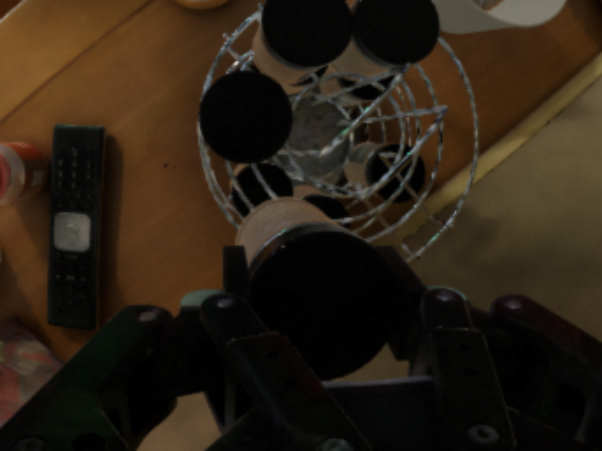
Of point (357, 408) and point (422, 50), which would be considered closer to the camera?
point (357, 408)

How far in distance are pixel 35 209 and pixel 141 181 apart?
10.8 centimetres

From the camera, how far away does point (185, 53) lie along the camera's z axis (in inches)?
17.87

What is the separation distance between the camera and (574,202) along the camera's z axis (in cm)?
33.9

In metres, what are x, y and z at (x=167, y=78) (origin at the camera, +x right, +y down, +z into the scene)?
(-0.118, -0.135, 0.455)

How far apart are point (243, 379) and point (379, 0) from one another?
0.208 m

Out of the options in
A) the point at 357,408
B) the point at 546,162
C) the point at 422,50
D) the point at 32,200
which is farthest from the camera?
the point at 32,200

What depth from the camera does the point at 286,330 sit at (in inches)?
5.74

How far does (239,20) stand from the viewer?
0.456 m

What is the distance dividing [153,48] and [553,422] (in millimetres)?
439

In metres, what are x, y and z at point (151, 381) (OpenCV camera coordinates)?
(-0.034, 0.037, 0.116)

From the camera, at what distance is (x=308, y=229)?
149 mm

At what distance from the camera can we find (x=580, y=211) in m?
0.327

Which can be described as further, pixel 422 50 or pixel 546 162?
pixel 546 162

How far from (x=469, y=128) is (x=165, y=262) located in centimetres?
32.3

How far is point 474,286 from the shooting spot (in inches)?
13.30

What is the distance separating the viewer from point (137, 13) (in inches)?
17.36
